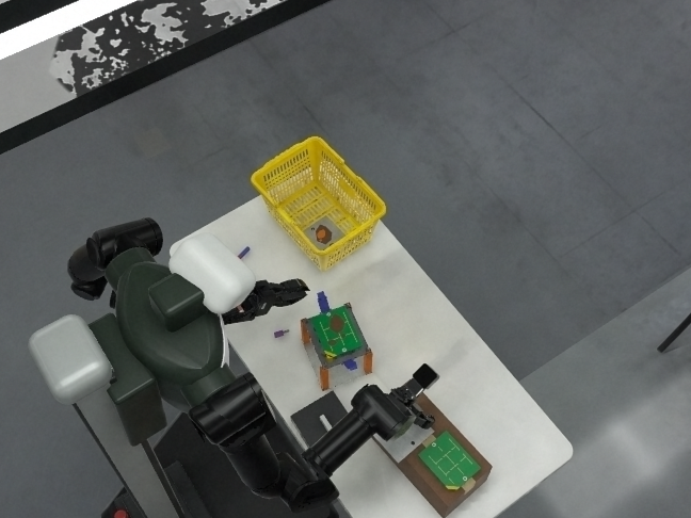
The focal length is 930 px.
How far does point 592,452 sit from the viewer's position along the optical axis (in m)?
3.206

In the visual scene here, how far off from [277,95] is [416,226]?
88.0cm

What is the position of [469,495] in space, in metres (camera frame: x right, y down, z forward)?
(0.323, 0.614, 2.442)

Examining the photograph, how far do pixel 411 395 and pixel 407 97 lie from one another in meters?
2.049

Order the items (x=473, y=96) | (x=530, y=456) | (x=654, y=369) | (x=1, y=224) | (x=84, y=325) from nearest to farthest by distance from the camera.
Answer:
(x=84, y=325)
(x=530, y=456)
(x=654, y=369)
(x=1, y=224)
(x=473, y=96)

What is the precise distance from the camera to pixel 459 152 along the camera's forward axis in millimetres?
3840

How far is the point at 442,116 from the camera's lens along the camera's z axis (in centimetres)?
393.5

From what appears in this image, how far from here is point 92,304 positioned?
11.436 feet

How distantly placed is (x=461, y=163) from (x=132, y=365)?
226.8 cm

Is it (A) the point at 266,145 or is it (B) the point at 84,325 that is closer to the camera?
(B) the point at 84,325

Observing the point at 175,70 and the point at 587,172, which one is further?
the point at 175,70

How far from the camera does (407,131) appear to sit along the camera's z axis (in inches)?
153.34

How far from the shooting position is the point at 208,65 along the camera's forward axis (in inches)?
160.42

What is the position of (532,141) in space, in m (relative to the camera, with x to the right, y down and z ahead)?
(0.786, -0.495, 3.872)

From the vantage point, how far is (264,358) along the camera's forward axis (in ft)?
8.682

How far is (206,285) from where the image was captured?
5.788 ft

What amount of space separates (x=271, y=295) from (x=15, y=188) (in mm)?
1827
